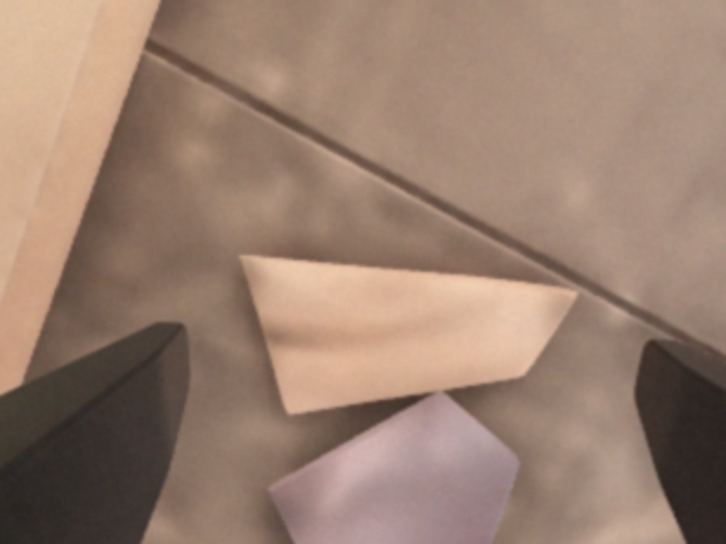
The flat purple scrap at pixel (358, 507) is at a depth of one hundred forty-one millimetres.
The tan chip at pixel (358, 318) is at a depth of one hundred twenty-nine millimetres.
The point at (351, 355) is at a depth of one hundred thirty-two millimetres.
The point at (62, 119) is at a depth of ninety millimetres.
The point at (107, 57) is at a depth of ninety-seven millimetres.
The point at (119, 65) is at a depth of one hundred five millimetres.
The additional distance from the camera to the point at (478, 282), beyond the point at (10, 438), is sixty millimetres.
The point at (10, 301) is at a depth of one hundred three millimetres.
